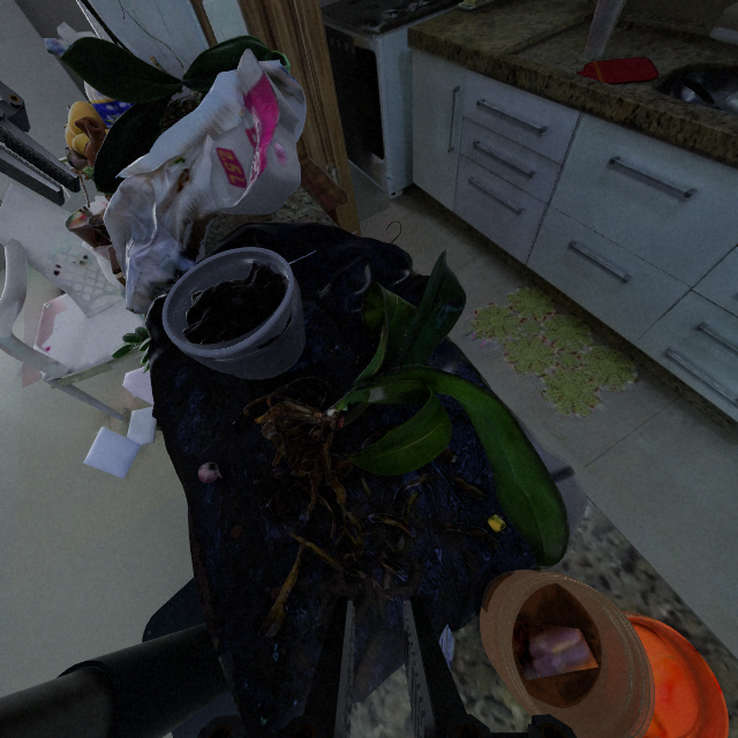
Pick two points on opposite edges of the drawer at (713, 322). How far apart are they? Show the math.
Actual size ≈ 15.8 cm
Edge pixels: (698, 346), (724, 308)
Apparent size = √((724 − 698)² + (346 − 308)²) = 46 px
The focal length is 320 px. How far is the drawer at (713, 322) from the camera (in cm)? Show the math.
Depth = focal length × actual size / apparent size = 320 × 15.8 / 46 = 109.9 cm
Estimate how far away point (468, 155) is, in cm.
163.5
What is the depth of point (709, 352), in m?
1.13
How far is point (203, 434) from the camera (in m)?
0.39
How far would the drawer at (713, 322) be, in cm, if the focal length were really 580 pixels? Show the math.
Depth = focal length × actual size / apparent size = 580 × 15.8 / 46 = 199.2 cm
